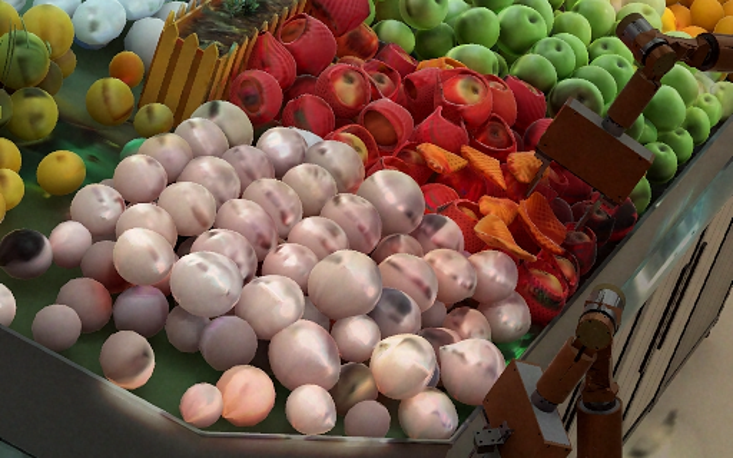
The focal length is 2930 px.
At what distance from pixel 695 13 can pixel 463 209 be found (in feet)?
3.585

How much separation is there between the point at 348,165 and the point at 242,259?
1.084 ft

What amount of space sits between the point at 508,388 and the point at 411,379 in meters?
0.206

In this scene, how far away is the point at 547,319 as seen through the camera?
4.363 meters

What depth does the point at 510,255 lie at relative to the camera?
14.366 feet

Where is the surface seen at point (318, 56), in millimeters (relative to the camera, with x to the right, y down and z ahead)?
(-74, -266, 4516)

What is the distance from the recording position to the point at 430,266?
13.706 ft

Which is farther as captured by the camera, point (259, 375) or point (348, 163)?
point (348, 163)

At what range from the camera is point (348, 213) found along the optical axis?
416.8 centimetres

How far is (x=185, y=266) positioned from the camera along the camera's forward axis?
3.920 metres

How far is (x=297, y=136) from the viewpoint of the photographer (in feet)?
14.071

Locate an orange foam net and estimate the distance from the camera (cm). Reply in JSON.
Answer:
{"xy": [550, 242], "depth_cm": 437.7}

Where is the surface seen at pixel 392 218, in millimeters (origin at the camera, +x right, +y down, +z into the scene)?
(38, -15, 4223)

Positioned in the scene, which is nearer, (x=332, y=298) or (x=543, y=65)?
(x=332, y=298)

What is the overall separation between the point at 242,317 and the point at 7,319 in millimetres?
314

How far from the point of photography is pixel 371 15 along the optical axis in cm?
477.3

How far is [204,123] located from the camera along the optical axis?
13.901 ft

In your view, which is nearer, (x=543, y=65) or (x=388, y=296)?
(x=388, y=296)
